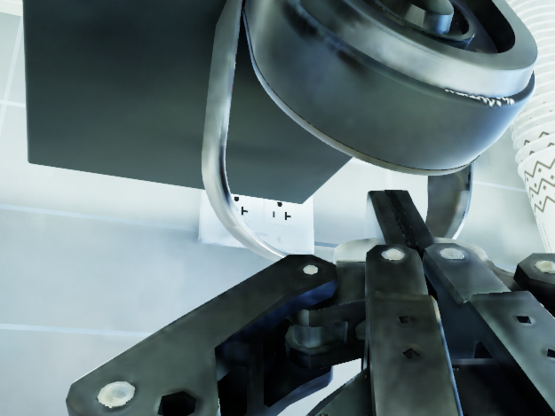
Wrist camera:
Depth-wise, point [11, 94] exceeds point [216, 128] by 314mm.
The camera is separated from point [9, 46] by 565mm.
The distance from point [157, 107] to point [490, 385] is 267mm.
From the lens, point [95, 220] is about 531mm away.
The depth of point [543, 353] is 88mm.
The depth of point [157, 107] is 325mm.
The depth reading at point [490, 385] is 92mm.
